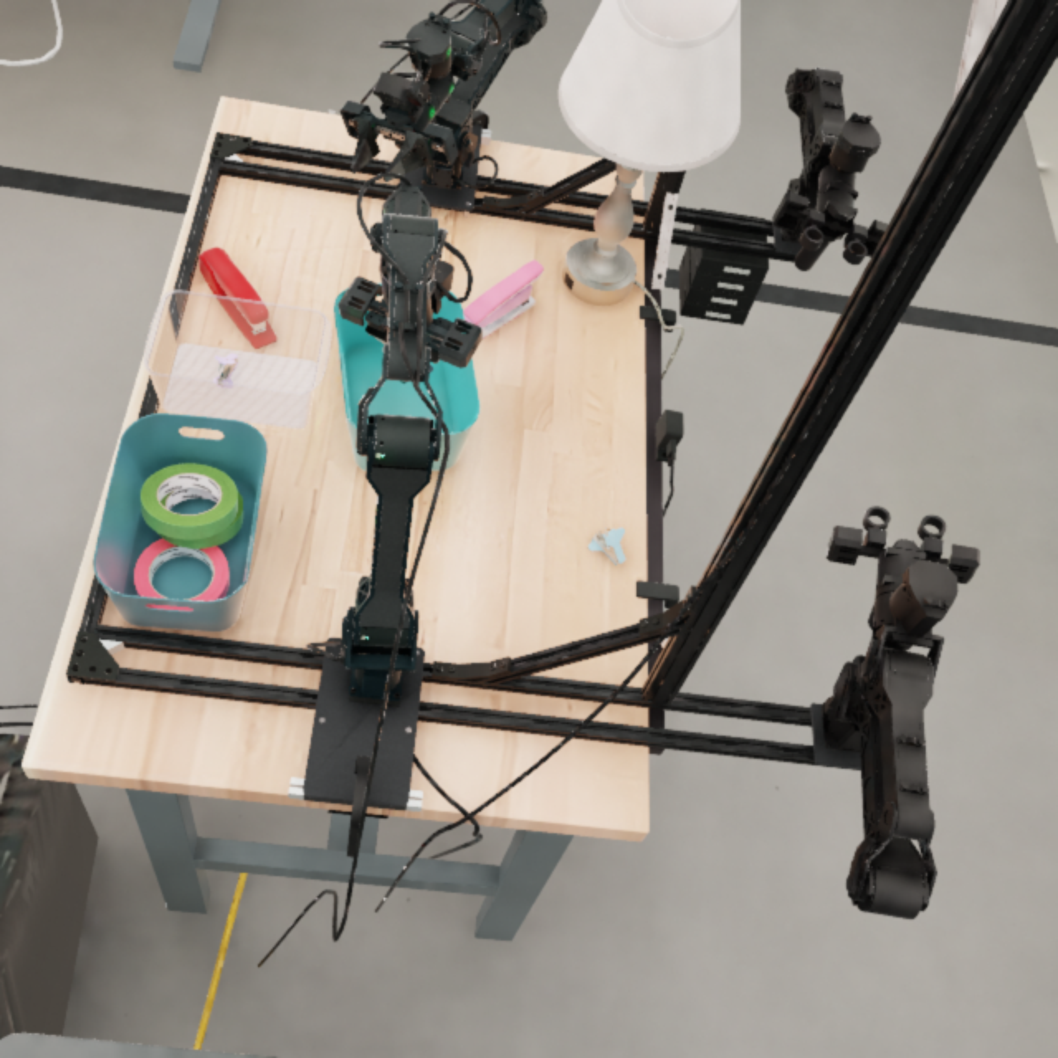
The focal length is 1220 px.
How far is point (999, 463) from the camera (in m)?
3.080
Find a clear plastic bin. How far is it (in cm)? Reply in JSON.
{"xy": [298, 338], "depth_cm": 180.1}
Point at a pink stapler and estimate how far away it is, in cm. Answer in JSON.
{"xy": [488, 311], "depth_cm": 186.6}
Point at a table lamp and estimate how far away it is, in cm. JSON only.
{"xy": [648, 71], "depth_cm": 152.4}
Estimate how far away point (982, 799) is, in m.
2.576
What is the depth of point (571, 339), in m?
1.942
